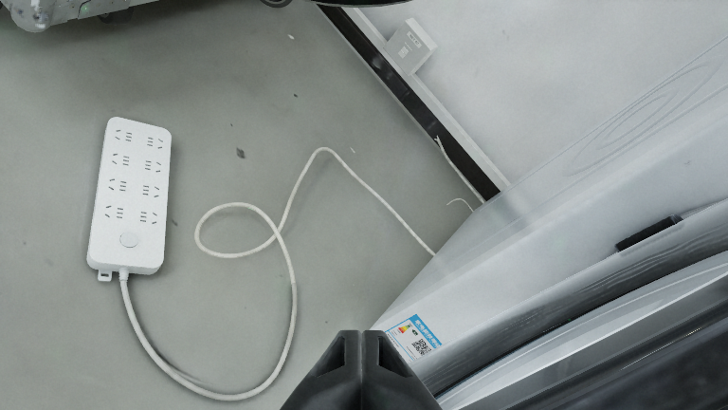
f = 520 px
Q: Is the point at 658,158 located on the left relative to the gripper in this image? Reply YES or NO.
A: NO.
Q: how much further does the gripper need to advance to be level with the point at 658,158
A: 36.3 centimeters.
